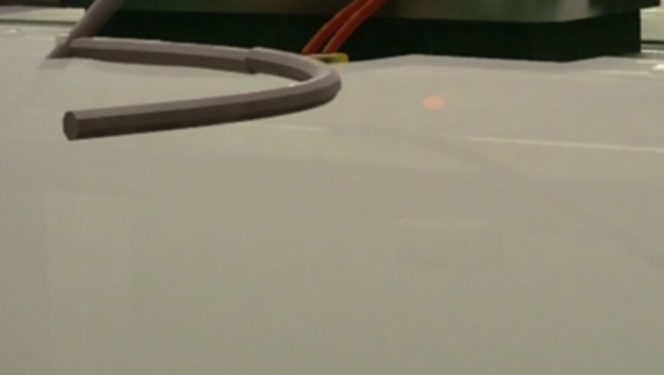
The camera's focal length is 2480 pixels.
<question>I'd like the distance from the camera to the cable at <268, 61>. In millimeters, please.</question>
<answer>~678 millimetres</answer>
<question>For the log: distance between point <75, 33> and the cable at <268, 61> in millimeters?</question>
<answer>~97 millimetres</answer>
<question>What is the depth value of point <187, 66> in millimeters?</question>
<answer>~721 millimetres</answer>
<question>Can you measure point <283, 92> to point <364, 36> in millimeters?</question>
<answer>~190 millimetres</answer>
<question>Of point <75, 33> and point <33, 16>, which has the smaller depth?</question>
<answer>Point <75, 33></answer>
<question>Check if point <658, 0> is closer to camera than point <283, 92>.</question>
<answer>No</answer>
